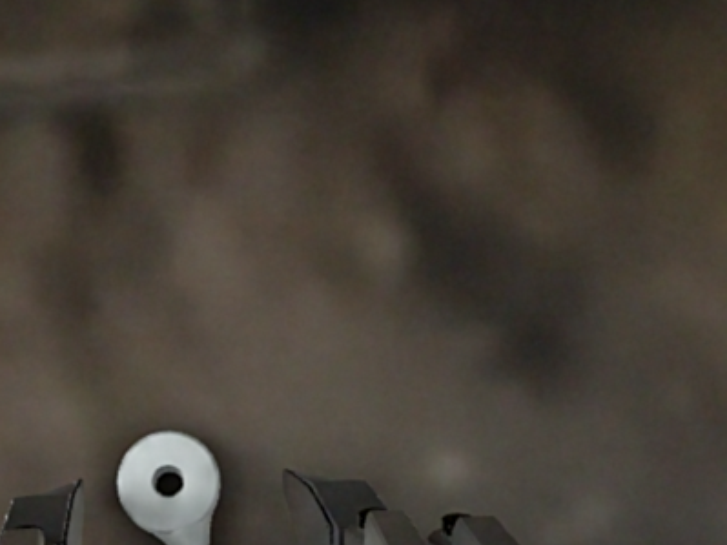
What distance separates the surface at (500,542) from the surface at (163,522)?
About 9.8 centimeters, straight-line.
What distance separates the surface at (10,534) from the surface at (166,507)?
About 7.9 centimeters, straight-line.
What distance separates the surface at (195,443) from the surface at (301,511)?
About 3.3 centimeters, straight-line.
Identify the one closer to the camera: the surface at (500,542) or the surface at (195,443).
Going with the surface at (500,542).
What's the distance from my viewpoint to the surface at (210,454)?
Somewhere near 23.0 centimeters.
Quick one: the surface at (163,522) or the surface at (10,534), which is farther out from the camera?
The surface at (163,522) is further.
